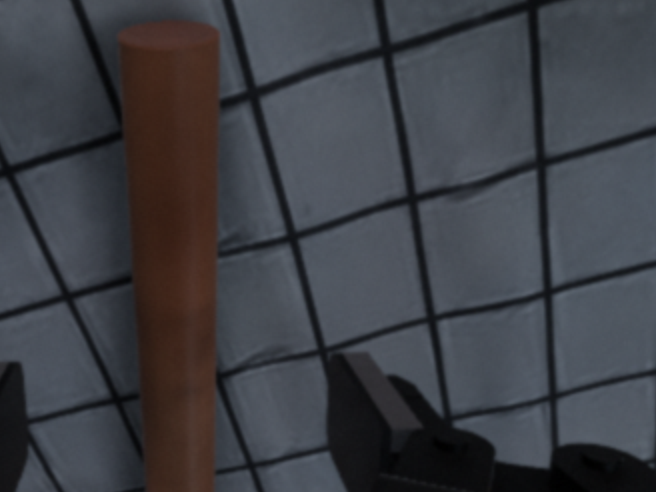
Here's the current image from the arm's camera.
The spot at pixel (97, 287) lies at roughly 24.0 centimeters from the camera.
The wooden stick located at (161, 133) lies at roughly 19.2 centimeters from the camera.
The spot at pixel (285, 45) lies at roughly 21.4 centimeters from the camera.
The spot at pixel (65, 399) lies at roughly 26.1 centimeters from the camera.
